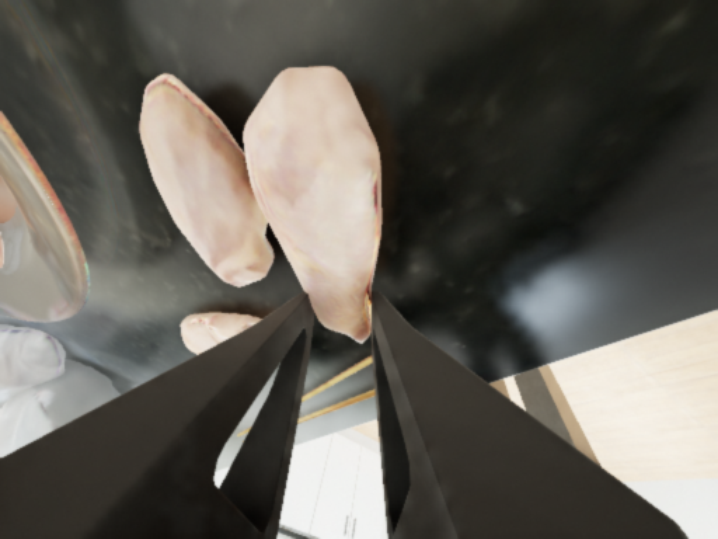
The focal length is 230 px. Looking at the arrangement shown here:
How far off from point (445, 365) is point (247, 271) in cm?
8.8

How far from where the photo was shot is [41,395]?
0.209 m

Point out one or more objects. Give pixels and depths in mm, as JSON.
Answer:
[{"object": "bamboo skewer", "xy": [345, 403], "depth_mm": 187}, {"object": "raw chicken wing", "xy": [204, 162], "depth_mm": 71}]

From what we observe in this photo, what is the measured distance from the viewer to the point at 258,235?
0.299 feet

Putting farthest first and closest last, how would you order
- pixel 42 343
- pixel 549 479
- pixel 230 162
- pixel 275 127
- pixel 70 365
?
pixel 70 365 → pixel 42 343 → pixel 230 162 → pixel 275 127 → pixel 549 479

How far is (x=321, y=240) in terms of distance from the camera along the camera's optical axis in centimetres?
6.3

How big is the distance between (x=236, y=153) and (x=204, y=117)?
1.1cm

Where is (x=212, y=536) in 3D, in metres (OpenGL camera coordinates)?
(-0.022, -0.039, -0.033)

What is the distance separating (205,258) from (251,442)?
0.074 metres

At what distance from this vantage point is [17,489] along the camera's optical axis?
2.1 cm

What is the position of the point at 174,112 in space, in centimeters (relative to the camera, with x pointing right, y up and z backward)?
(-5.2, 4.4, -6.4)

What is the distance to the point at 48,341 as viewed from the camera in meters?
0.226

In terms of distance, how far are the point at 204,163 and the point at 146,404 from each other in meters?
0.068

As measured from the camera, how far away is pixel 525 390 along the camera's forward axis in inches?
15.81

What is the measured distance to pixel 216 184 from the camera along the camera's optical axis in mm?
75

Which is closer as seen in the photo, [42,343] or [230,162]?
[230,162]

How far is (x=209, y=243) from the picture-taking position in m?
0.091

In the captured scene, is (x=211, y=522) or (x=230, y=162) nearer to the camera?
(x=211, y=522)
